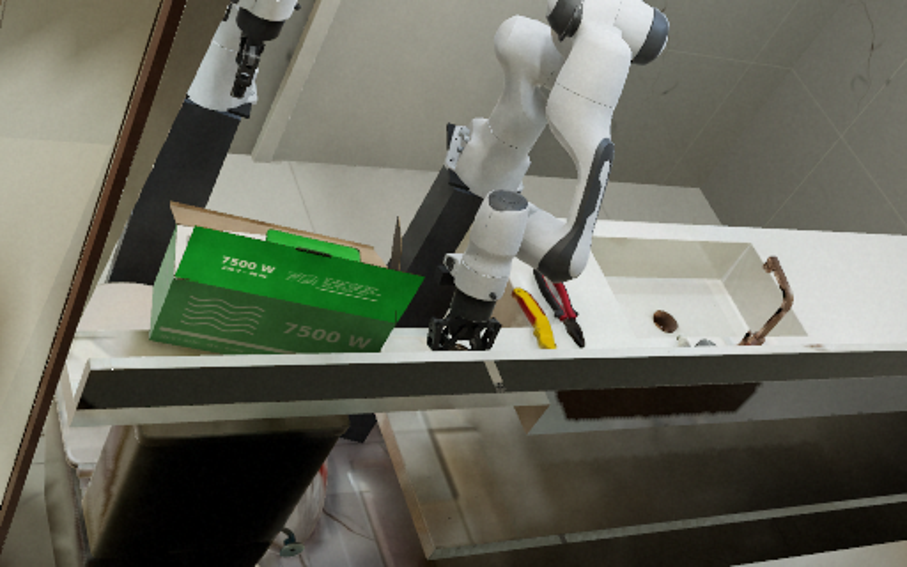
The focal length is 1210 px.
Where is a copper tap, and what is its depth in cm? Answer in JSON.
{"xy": [780, 279], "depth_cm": 249.0}
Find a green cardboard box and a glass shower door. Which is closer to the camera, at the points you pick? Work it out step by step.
Green cardboard box: at (325, 303), depth ≈ 194.5 cm
Glass shower door: at (82, 291), depth ≈ 161.0 cm
Compare the depths: 161.0 < 194.5
Closer to the camera: glass shower door
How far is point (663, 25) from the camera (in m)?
2.080
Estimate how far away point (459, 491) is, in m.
2.821
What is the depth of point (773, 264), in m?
2.504
